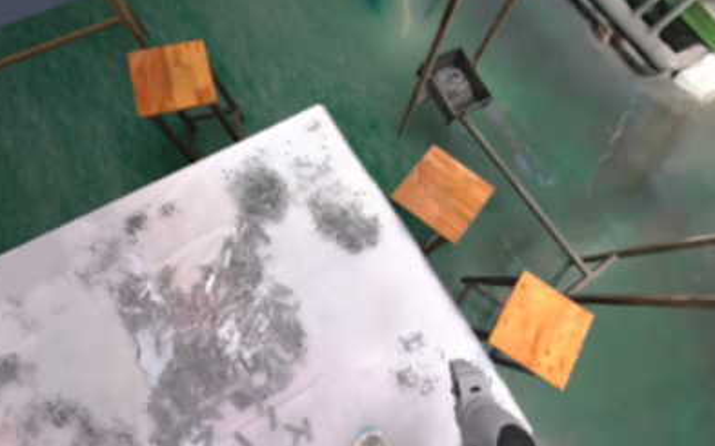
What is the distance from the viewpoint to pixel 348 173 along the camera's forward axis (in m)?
1.094

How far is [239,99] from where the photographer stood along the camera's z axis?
198.2 centimetres

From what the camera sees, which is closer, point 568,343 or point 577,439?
point 568,343

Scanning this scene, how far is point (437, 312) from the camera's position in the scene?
1020 millimetres

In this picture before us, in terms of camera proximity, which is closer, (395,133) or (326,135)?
(326,135)

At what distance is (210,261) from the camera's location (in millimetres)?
1010

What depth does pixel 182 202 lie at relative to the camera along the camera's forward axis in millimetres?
1040

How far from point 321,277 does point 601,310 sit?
1.728m

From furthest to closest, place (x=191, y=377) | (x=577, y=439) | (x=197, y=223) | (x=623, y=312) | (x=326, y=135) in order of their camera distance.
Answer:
(x=623, y=312)
(x=577, y=439)
(x=326, y=135)
(x=197, y=223)
(x=191, y=377)

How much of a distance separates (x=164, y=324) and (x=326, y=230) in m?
0.527

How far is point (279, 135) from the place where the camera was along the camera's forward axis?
1.106 m

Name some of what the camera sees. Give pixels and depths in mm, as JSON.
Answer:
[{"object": "stool", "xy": [539, 312], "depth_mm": 1203}]

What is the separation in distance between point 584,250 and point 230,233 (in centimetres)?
193.9

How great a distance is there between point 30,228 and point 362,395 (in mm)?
1933

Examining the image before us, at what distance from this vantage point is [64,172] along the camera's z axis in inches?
72.02

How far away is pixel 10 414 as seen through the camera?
901 millimetres

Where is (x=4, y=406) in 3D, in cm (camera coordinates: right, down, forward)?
(-91.3, 47.3, 90.3)

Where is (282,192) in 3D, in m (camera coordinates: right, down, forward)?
(-0.237, -0.102, 1.065)
